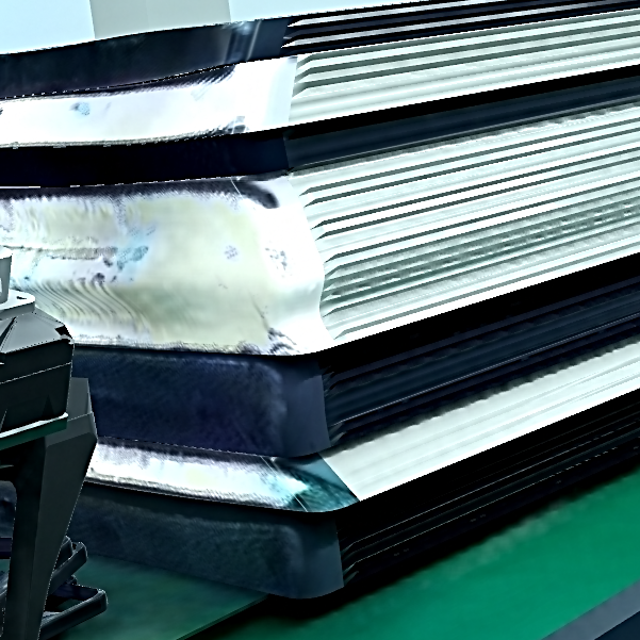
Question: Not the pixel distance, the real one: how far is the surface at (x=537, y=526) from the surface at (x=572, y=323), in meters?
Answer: 0.092 metres

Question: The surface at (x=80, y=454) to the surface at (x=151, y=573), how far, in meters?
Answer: 0.272 metres

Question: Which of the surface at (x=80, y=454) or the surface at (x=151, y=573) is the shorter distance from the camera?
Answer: the surface at (x=80, y=454)

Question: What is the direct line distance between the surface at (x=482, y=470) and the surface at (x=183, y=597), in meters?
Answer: 0.140 metres

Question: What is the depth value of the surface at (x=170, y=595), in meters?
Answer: 0.690 metres

